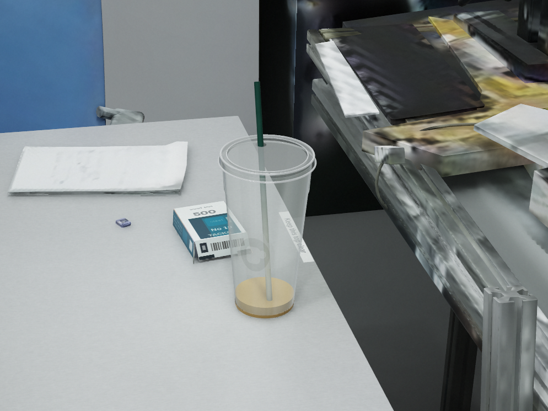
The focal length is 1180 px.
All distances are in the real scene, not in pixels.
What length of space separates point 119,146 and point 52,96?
305 mm

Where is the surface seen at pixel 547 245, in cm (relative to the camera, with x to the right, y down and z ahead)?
(31.4, 4.6, 135.9)

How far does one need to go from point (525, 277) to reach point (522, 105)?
29.4 cm

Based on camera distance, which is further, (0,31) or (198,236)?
(0,31)

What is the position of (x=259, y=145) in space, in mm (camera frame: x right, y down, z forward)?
(-14, -60, 1197)

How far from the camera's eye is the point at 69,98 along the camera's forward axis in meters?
1.826

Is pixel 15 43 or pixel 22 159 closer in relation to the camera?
pixel 22 159

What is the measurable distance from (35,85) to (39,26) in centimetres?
9.1

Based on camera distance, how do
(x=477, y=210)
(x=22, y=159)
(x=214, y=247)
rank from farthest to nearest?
(x=22, y=159) → (x=477, y=210) → (x=214, y=247)

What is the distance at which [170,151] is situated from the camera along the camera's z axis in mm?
1563

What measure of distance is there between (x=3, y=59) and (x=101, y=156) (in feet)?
1.266

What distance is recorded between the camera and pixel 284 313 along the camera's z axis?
1.228m

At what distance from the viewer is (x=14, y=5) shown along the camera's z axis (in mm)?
1826

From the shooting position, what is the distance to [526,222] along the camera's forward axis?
140.5 centimetres

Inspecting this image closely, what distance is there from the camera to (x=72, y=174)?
150.0 centimetres

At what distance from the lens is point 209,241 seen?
4.345ft

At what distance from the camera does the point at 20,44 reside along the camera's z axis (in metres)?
1.833
